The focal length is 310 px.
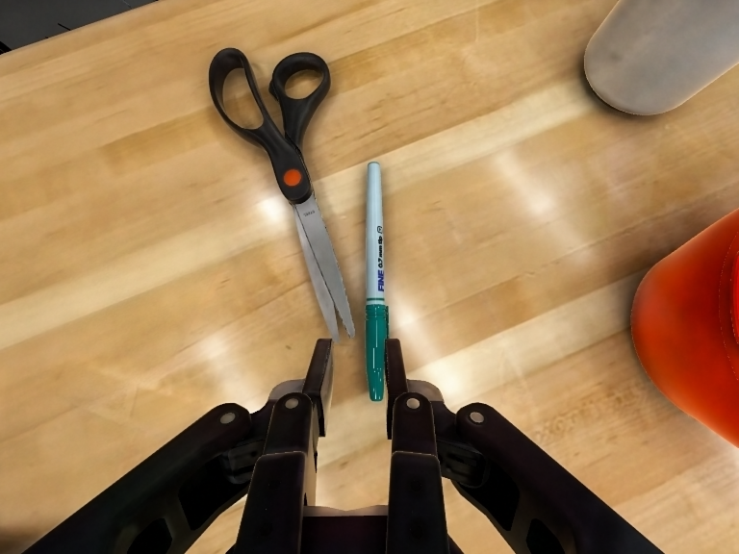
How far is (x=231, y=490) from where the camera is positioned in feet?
0.31

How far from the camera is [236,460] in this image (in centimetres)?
9.1

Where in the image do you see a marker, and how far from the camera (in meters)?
(371, 233), 0.180 meters

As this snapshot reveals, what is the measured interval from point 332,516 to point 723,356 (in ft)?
0.50

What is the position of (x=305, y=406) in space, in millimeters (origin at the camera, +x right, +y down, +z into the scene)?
(-20, 40, 95)

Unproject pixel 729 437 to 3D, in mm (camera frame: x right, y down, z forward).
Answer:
(152, 68, 130)

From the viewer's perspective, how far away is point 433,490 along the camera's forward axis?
67 millimetres

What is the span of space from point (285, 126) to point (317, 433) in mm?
173

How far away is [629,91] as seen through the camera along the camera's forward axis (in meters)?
0.18

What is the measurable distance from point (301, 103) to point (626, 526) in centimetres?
22.8

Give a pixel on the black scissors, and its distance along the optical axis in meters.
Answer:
(301,183), 0.180 meters

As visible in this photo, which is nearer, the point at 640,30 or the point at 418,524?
the point at 418,524

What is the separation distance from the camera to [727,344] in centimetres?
11.3

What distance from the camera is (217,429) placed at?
0.288ft

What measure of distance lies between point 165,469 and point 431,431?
0.226ft

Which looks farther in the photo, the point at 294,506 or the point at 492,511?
the point at 492,511

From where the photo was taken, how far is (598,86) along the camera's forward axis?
19.3cm

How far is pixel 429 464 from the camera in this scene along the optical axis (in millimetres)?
73

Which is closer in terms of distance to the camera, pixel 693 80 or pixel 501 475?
pixel 501 475
